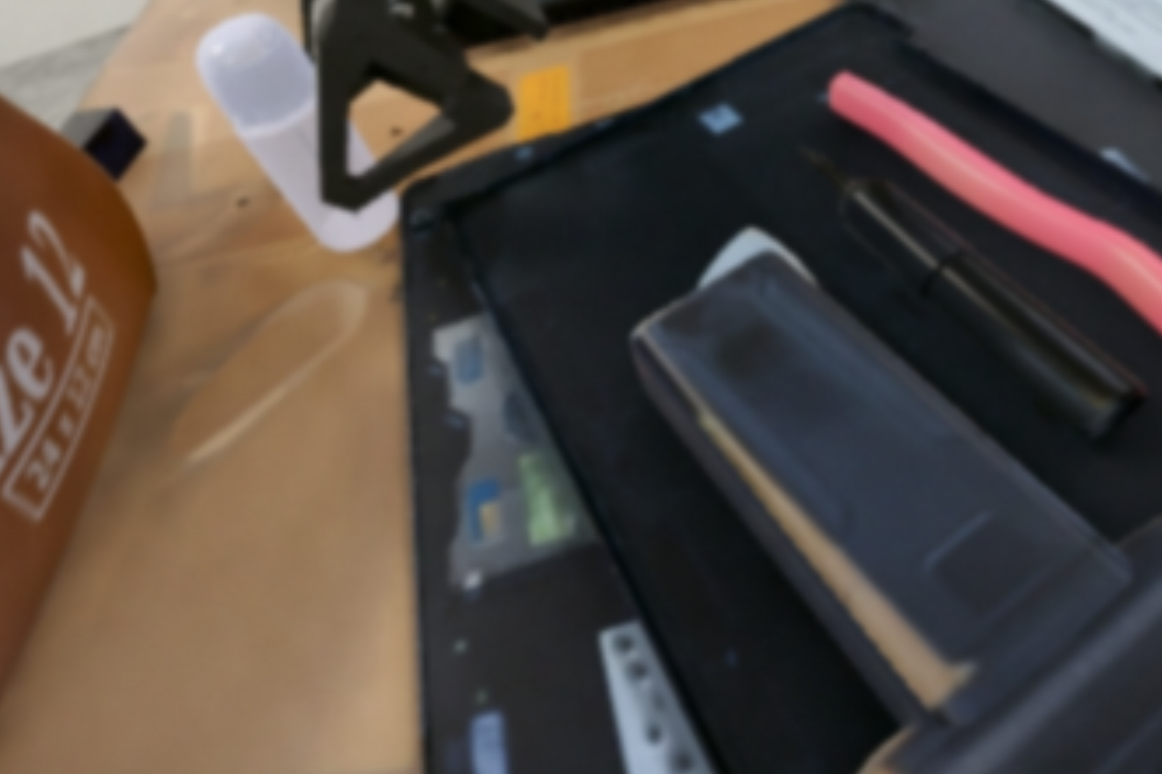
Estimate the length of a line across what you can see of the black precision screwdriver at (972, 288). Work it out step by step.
Physical span ≈ 12.0 cm
Edges: (818, 154), (1123, 421)
Span in pixels = sqrt((1123 - 818)^2 + (421 - 154)^2) = 405 px
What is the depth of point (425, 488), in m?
0.228
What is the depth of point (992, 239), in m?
0.223
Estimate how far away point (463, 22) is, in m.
0.260
